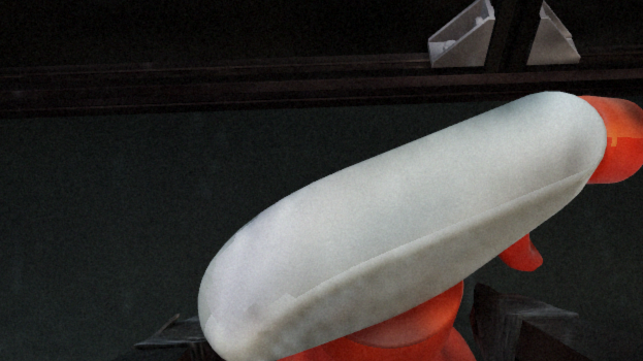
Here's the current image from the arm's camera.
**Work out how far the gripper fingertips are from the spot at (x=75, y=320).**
15.3 centimeters

